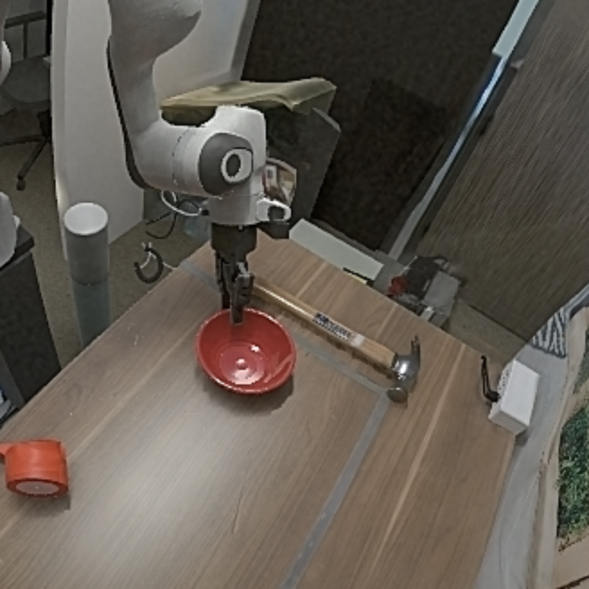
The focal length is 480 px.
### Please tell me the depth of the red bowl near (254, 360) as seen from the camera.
approx. 82.3cm

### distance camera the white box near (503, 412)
approx. 81.4cm

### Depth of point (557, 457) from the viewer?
approx. 63.7cm

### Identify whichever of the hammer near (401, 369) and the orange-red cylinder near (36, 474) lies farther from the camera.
the hammer

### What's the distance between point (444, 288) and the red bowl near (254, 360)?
approx. 151.9cm

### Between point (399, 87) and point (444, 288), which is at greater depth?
point (444, 288)

